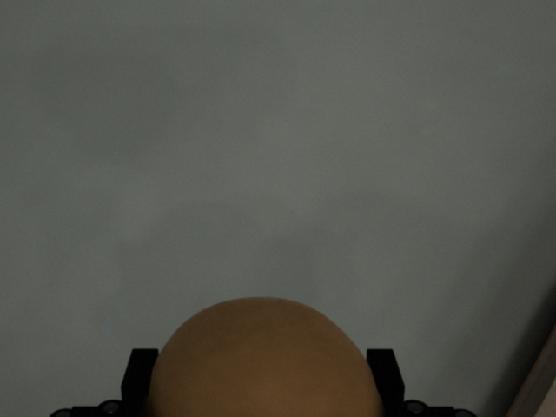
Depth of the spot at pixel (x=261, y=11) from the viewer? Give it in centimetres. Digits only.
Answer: 33.1
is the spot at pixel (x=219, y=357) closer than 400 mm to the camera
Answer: yes
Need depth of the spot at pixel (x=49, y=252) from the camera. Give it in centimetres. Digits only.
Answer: 27.4
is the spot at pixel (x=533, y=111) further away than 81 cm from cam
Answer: no
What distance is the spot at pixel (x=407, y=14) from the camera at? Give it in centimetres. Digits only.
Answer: 34.3
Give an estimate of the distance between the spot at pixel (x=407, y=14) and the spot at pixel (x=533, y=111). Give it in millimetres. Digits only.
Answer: 77
